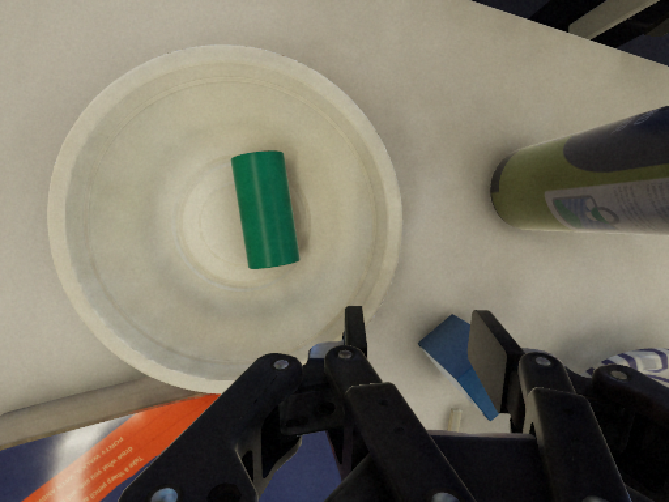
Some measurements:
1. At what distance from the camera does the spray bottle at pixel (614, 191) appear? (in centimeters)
Approximately 16.1 centimetres.
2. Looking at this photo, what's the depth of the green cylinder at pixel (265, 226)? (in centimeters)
Approximately 21.4 centimetres.
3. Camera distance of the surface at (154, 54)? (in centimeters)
Approximately 23.0 centimetres.
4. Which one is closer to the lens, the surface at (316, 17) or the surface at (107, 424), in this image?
The surface at (107, 424).
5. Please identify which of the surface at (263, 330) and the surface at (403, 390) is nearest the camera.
The surface at (263, 330).
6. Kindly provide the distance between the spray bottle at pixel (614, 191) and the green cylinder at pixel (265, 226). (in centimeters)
Approximately 15.5 centimetres.
